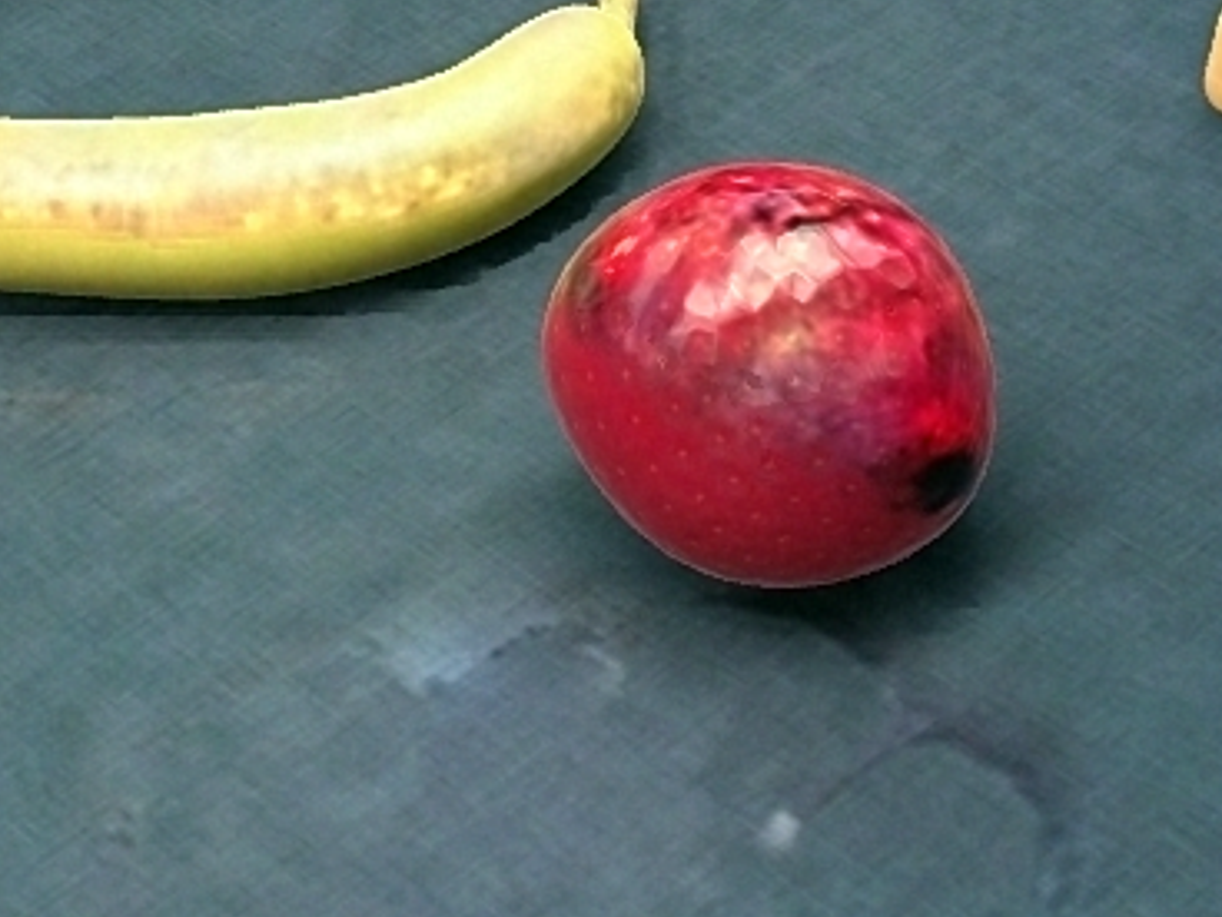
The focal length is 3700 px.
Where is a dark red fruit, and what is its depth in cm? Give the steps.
Location: (821, 456)
Endpoints: (677, 179), (873, 571)
Span in pixels = √((873 − 677)² + (571 − 179)²) = 438 px
Real span ≈ 7.8 cm
Depth = focal length × real span / span in pixels = 3700 × 7.8 / 438 = 65.9 cm
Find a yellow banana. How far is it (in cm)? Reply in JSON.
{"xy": [124, 201], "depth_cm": 75.4}
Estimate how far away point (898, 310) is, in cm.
64.0
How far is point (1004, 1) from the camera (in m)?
0.815
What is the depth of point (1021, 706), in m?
0.656
